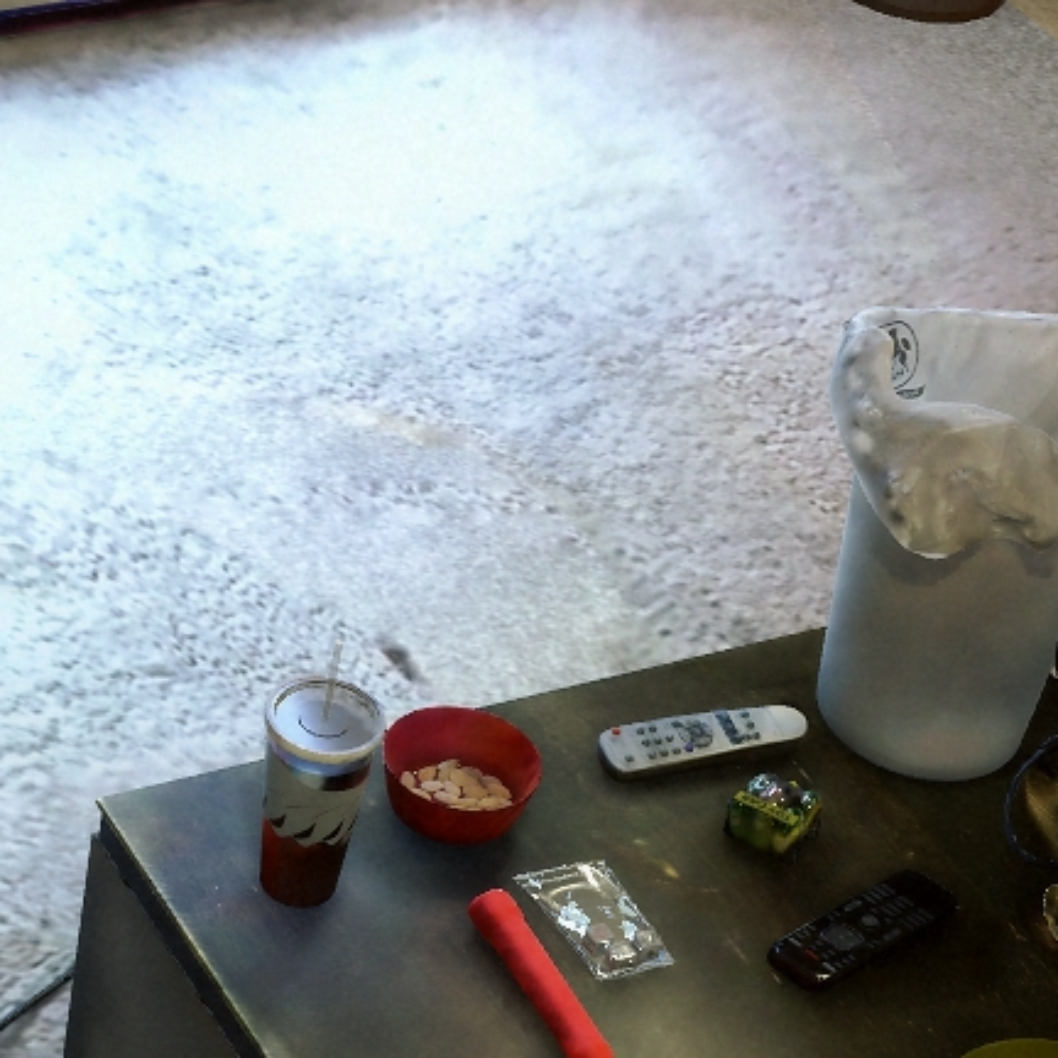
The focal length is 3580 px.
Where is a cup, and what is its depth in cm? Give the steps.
Location: (319, 799)
Edges: (321, 903), (325, 673)
Size in pixels = sqrt((325 - 321)**2 + (903 - 673)**2) = 230 px
Real size ~ 16.9 cm
Distance from the camera = focal length * real size / size in pixels = 3580 * 16.9 / 230 = 263.1 cm
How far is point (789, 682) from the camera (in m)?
2.808
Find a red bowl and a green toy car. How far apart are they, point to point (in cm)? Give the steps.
Red bowl: pixel (442, 726), depth ~ 266.6 cm
Green toy car: pixel (789, 811), depth ~ 261.3 cm
Offset in the image plane ~ 25.7 cm
Depth offset = 266.6 - 261.3 = 5.3 cm
Straight-line distance = sqrt(offset in the image plane**2 + depth offset**2) = sqrt(25.7**2 + 5.3**2) = 26.2 cm
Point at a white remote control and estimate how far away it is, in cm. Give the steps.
Location: (628, 760)
Edges: (597, 758), (808, 723)
Size in pixels = sqrt((808 - 597)**2 + (758 - 723)**2) = 214 px
Real size ~ 17.0 cm
Distance from the camera = focal length * real size / size in pixels = 3580 * 17.0 / 214 = 284.4 cm
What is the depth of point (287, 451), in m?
3.650
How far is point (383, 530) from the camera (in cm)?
356.1
